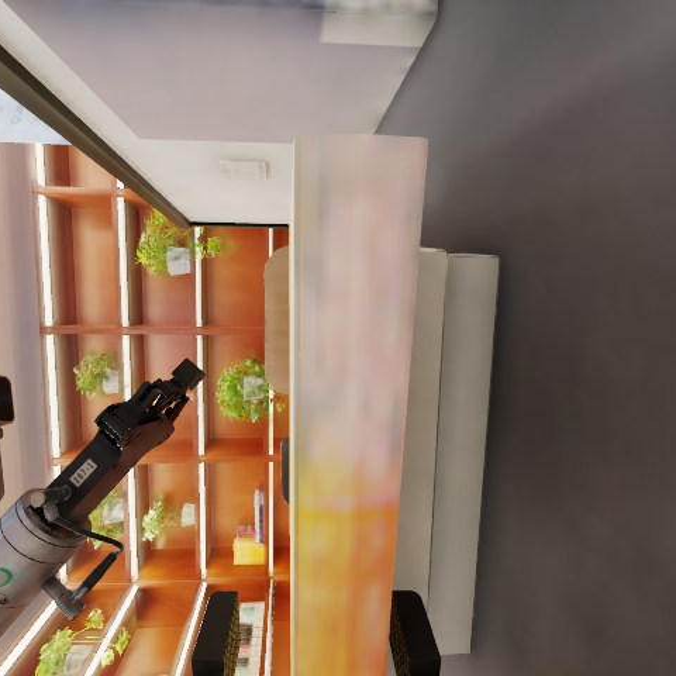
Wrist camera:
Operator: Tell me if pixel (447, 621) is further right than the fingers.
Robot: yes
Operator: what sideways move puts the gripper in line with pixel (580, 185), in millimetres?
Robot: 74 mm right
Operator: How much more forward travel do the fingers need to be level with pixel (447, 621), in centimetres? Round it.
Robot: 5 cm
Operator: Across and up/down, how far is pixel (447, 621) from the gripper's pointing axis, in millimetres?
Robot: 59 mm right; 53 mm down
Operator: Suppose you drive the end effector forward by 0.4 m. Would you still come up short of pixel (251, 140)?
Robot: no
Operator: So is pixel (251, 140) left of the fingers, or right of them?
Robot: left
